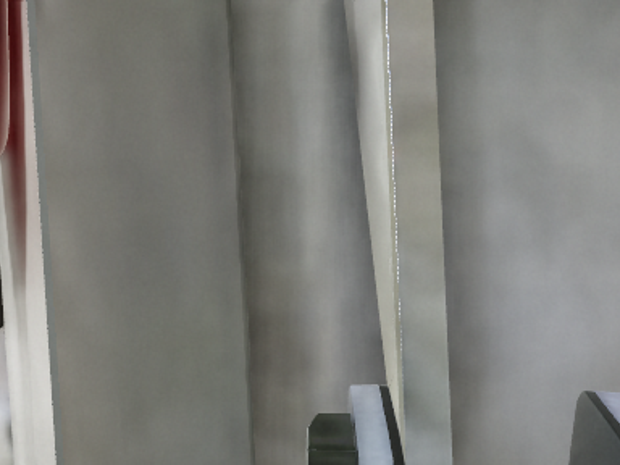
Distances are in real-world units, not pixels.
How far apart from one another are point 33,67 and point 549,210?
0.133 metres

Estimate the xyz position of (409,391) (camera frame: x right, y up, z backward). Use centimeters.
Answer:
(2.1, -3.3, -20.4)

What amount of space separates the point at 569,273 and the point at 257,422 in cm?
8.9

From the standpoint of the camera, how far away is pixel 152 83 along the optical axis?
0.620ft

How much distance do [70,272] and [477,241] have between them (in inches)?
4.07

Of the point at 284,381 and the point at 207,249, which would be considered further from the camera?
the point at 284,381

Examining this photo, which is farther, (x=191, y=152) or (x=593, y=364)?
(x=593, y=364)

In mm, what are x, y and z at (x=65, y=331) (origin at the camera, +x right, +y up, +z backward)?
(-47, -19, -185)

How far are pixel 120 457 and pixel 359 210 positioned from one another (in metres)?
0.080

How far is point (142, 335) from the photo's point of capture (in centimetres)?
19.0

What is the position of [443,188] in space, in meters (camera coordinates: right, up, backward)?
(0.032, 0.011, -0.236)

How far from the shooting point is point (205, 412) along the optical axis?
0.195 metres

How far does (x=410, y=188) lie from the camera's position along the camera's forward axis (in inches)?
7.96

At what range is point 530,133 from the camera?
0.244 meters

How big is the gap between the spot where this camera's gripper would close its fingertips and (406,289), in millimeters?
44

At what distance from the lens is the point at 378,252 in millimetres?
208

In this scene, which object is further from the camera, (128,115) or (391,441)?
(128,115)

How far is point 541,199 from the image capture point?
0.806ft

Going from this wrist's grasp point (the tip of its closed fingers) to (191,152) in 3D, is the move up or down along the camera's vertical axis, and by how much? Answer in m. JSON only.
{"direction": "up", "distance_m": 0.052}

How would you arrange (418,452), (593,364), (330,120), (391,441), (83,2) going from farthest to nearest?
1. (593,364)
2. (330,120)
3. (418,452)
4. (83,2)
5. (391,441)

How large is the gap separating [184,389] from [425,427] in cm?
5.2

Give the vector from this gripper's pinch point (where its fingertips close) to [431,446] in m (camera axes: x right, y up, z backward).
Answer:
(-0.003, -0.010, -0.039)

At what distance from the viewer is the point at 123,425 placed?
189 mm

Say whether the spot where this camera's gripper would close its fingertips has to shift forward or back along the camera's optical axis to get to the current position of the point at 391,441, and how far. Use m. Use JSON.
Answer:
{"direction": "back", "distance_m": 0.026}

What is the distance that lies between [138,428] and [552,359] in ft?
0.368

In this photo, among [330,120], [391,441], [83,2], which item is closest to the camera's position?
[391,441]

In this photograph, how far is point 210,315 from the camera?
0.638 ft
